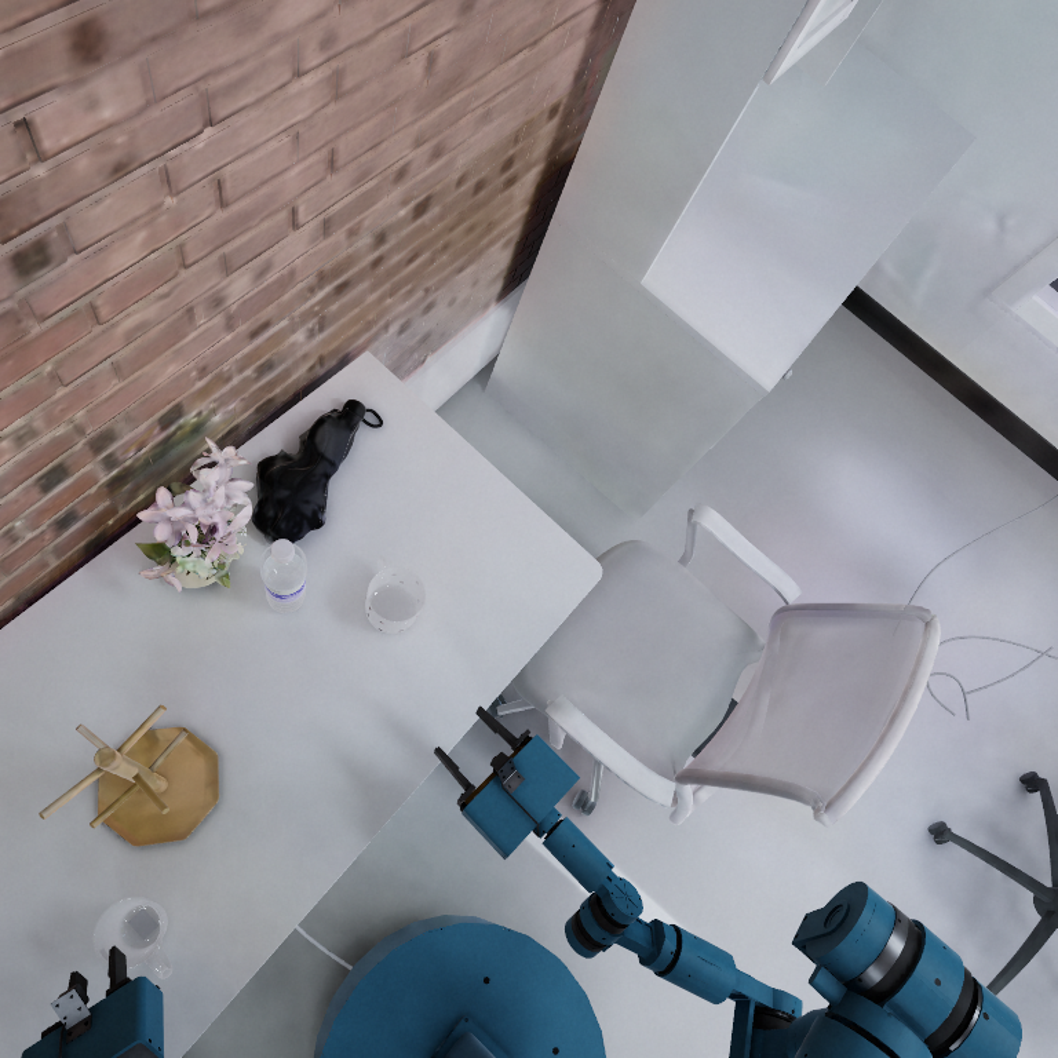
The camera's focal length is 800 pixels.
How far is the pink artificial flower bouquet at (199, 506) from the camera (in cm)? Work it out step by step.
True span: about 20.5 cm
Endpoints: (170, 585), (221, 450)
Span in the image = sqrt((221 - 170)^2 + (585 - 450)^2) = 144 px
Distance = focal length * true span / span in the image = 800 * 20.5 / 144 = 113.9 cm
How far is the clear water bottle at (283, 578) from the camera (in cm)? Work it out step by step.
True span: about 6.0 cm
Endpoints: (261, 578), (305, 578)
Span in the image = 305 - 261 = 44 px
Distance = focal length * true span / span in the image = 800 * 6.0 / 44 = 109.1 cm
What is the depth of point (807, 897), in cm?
207.3
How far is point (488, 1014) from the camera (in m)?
1.53
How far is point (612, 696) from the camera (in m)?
1.67
